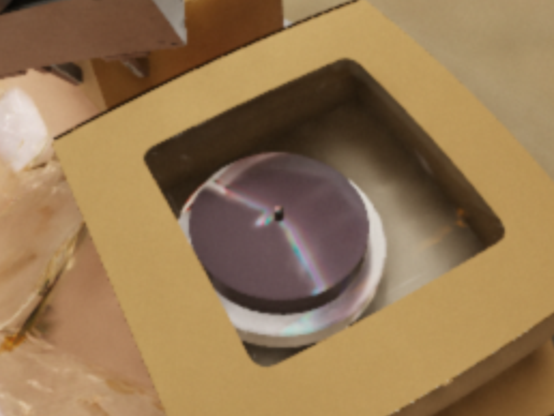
Input: Tell me how much more distant the surface at (61,312) is than the open brown window box near (295,254).
Output: The surface at (61,312) sits 155 mm further back.
Input: Pick the farther one: the surface at (24,404) or the surface at (198,399).
Output: Farther: the surface at (24,404)
Input: I need to know if the surface at (211,296) is closer than 80 mm to the camera.
Output: No.
Input: distance camera the surface at (525,271)
Output: It's roughly 171 mm from the lens.
Input: How far does the camera sit from the surface at (106,281)?
Output: 343 mm, roughly.
